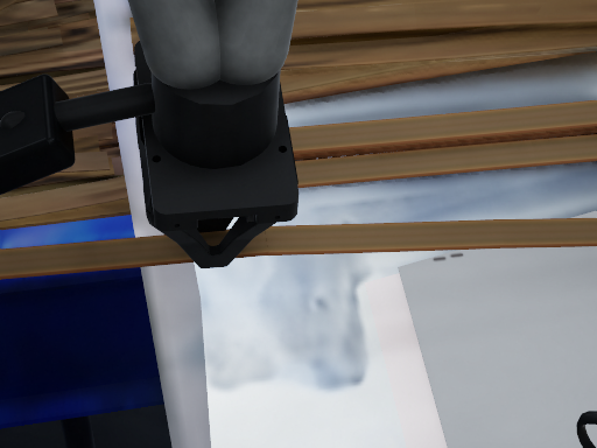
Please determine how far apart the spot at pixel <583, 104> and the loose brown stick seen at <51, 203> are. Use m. 0.47
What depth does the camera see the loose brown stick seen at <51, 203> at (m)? 1.54
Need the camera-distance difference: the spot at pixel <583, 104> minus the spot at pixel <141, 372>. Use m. -0.39
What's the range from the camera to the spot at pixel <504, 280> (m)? 1.15
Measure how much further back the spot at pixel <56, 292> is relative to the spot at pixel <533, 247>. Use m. 0.34
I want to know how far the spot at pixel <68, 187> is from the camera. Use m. 1.55
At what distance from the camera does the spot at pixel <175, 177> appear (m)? 0.99
